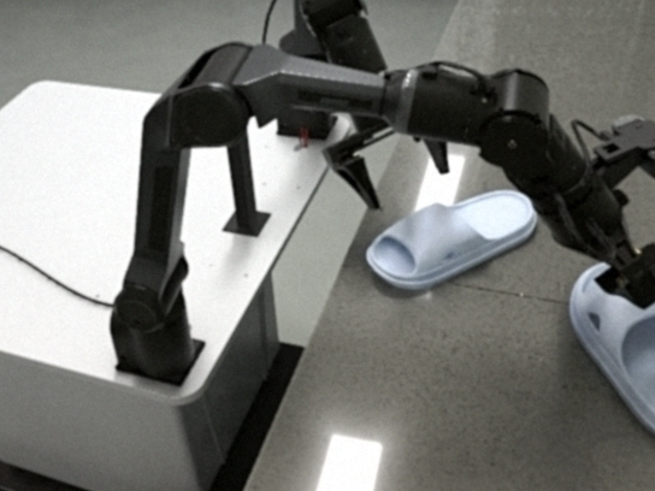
| depth reading for the point at <220, 208> | 120.1 cm |
| camera-nearest of the point at <183, 355> and the point at <550, 372> | the point at <550, 372> |
| range to the point at <211, 372> | 94.6 cm |
| shallower of the point at <230, 432> and the point at <369, 419> | the point at <369, 419> |
| distance camera to the point at <647, 347> | 80.4 cm |
| the point at <230, 432> → the point at <183, 355> length | 56.0 cm |
| Distance (the point at <220, 208>, the point at <369, 419>) | 54.2 cm |
